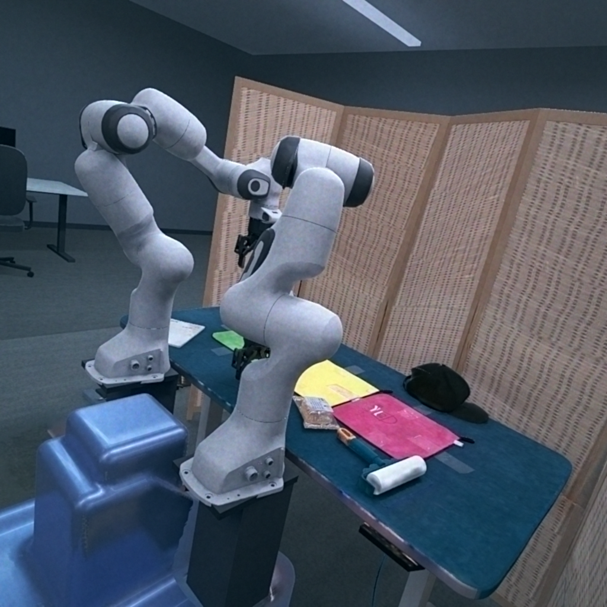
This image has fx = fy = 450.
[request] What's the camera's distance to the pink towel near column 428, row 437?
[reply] Close to 1.23 m.
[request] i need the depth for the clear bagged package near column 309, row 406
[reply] The camera is 1.19 m from the clear bagged package near column 309, row 406.
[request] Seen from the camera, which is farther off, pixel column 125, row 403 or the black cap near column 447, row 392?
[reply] The black cap near column 447, row 392 is more distant.
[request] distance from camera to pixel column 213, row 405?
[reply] The camera is 1.83 m from pixel column 213, row 405.
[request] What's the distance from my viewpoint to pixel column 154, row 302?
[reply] I'd say 1.18 m.
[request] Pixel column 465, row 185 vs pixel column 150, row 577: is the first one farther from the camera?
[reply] Yes.
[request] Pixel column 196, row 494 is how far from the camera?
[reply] Estimated at 0.84 m.
